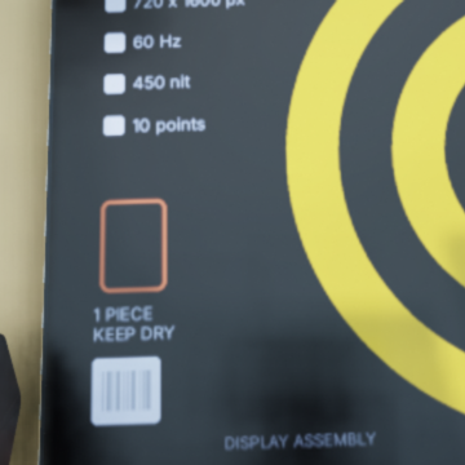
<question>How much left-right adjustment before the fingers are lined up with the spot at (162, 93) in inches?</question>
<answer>left by 1 inch</answer>
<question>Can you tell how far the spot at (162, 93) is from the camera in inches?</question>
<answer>5 inches</answer>
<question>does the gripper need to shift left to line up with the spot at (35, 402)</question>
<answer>yes</answer>
